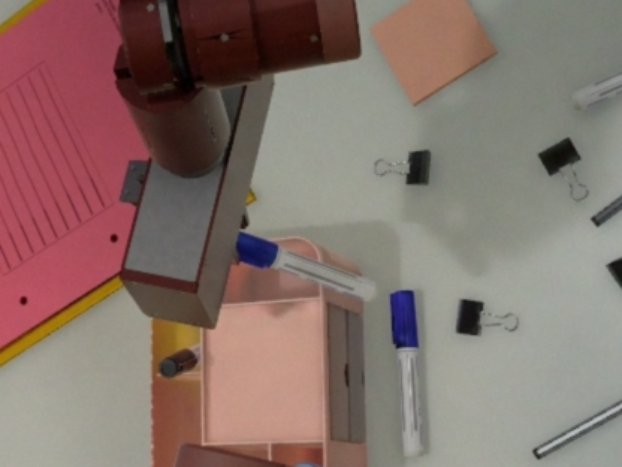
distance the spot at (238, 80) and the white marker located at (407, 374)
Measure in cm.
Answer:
48.2
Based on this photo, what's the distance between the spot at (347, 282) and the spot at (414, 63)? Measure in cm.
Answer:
23.6
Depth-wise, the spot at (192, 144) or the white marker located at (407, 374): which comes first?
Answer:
spot at (192, 144)
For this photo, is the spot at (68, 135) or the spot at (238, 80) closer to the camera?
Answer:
spot at (238, 80)
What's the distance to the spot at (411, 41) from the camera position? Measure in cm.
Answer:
111.8
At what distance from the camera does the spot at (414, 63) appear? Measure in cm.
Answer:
111.4
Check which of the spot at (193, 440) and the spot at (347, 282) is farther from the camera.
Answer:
spot at (193, 440)
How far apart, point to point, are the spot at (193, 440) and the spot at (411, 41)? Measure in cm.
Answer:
35.8
